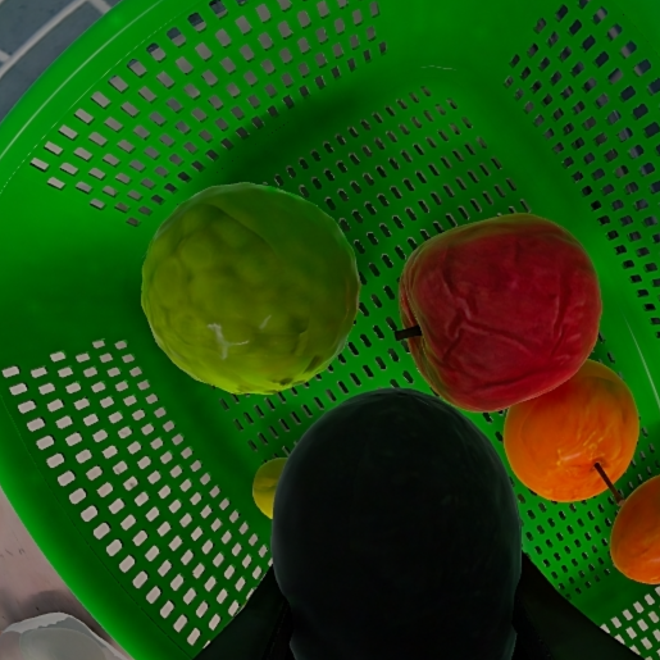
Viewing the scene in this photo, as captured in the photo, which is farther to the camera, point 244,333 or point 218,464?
point 218,464

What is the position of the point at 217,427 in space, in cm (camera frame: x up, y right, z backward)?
(-4.6, -5.5, -19.0)

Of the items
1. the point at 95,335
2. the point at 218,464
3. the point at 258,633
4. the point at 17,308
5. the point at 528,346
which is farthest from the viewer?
the point at 218,464

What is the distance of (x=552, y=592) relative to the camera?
2.21 inches

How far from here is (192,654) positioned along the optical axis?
4.30 inches

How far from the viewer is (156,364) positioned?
0.187 meters

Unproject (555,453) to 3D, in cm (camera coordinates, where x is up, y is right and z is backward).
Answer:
(-4.5, 8.0, -12.7)

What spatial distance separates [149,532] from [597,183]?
0.720ft

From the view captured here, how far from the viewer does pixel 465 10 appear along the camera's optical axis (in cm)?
12.2

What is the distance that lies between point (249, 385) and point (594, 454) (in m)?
0.123

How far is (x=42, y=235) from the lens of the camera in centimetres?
13.3

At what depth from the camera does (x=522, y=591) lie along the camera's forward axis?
59 mm

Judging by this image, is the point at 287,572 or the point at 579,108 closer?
the point at 287,572

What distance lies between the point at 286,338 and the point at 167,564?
189 millimetres

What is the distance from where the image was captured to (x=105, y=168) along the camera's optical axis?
0.430 ft

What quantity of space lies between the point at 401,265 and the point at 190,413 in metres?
0.120

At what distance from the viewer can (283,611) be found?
0.062m
